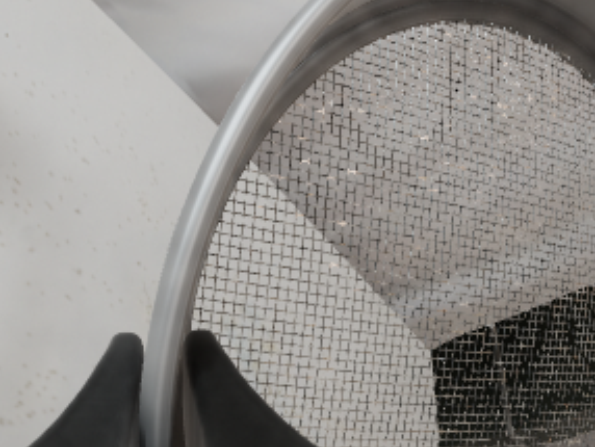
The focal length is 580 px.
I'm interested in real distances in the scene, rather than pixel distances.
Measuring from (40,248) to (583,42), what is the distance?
0.275 metres

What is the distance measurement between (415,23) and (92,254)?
248mm

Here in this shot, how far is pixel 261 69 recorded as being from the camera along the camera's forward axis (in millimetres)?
90

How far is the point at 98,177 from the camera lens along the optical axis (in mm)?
357

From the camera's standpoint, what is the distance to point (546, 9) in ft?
0.538

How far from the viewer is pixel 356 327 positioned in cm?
67.0

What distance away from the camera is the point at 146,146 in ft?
1.366

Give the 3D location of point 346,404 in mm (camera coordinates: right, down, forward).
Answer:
(56, 184, 581)

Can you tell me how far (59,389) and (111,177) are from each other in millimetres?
151

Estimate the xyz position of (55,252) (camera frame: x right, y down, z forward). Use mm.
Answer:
(-134, 18, 304)

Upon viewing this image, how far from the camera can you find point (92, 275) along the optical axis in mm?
325

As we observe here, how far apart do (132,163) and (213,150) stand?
32.4cm

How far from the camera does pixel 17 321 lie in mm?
266

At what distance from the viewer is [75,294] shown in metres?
0.309

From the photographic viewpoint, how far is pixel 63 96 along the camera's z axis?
34.9 centimetres

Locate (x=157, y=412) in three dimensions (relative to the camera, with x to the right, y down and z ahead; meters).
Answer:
(-0.020, 0.029, 0.084)

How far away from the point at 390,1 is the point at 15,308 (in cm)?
23.1
